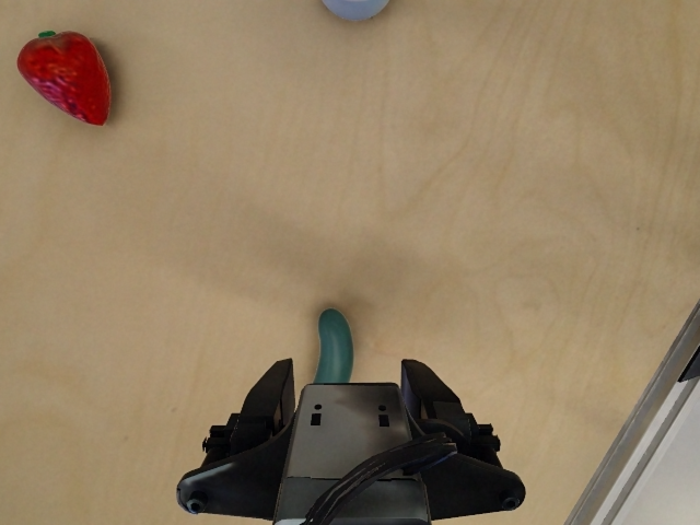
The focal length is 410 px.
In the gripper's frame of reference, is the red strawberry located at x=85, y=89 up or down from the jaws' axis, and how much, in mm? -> up: 133
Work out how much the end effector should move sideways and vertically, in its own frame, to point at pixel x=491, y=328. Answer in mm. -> right: 93, down: 11
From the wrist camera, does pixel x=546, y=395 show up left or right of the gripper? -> right
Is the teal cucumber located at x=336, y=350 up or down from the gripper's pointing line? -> down
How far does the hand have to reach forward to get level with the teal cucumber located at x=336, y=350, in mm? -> 62
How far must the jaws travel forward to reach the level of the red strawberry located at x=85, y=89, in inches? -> 2.7
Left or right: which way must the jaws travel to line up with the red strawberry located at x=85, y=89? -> left
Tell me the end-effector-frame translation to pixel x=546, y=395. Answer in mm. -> right: 132, down: 57, forward: 82
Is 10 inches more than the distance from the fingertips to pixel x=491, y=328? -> yes
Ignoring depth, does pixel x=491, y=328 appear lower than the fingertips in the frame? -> no
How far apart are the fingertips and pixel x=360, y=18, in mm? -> 200
